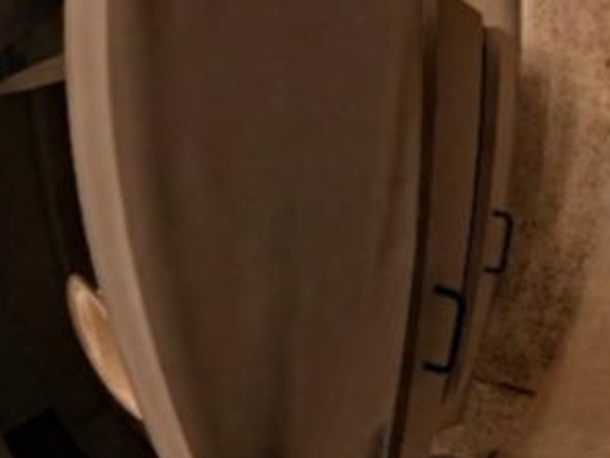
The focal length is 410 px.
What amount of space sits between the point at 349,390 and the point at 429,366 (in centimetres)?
24.5

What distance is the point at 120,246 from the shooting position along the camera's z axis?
0.070m

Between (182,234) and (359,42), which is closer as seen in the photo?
(182,234)

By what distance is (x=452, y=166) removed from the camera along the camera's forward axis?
0.319m

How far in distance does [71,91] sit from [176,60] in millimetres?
22

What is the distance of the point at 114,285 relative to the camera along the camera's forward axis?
0.256 feet

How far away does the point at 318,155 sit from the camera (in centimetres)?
11.0

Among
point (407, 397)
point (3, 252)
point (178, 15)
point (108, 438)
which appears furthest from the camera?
point (108, 438)

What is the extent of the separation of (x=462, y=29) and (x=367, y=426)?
296mm

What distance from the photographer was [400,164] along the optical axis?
155 mm

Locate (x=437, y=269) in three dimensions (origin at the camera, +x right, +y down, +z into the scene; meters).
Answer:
(0.115, 0.035, 0.340)

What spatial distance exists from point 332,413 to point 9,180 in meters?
0.483

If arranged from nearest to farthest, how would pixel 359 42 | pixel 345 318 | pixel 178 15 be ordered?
pixel 178 15 < pixel 359 42 < pixel 345 318

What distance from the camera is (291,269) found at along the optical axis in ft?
0.360

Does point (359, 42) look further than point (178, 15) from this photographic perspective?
Yes

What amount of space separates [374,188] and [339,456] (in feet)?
0.403

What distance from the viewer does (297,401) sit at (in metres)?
0.126

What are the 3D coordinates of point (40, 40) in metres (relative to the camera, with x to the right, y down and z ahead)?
(-0.117, -0.079, 0.138)

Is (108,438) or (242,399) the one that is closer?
(242,399)

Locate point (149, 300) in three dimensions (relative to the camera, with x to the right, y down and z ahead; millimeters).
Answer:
(-30, 14, 74)

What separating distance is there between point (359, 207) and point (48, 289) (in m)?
0.524

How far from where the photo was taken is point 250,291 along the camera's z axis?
0.098m

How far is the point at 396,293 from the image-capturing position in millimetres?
179
